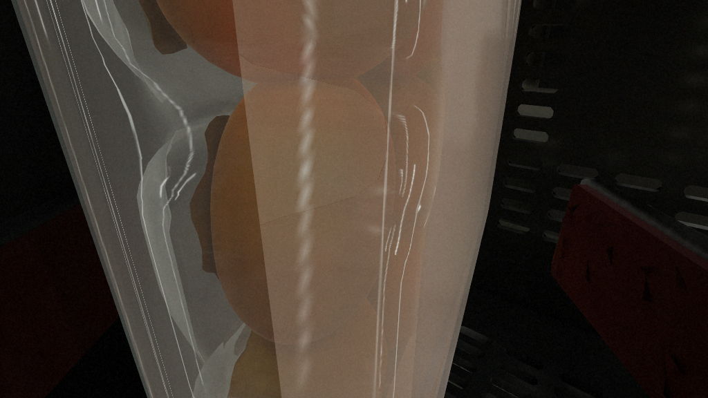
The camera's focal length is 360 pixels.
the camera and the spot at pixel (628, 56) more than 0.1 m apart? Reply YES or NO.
YES.
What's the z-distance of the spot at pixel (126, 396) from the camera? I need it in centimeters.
11.3 cm.
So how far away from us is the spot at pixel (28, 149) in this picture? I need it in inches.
3.2 in.
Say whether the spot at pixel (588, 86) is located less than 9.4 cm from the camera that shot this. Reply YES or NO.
NO.
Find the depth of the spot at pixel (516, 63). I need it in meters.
0.256 m.
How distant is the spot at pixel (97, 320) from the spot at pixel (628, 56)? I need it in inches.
11.2 in.
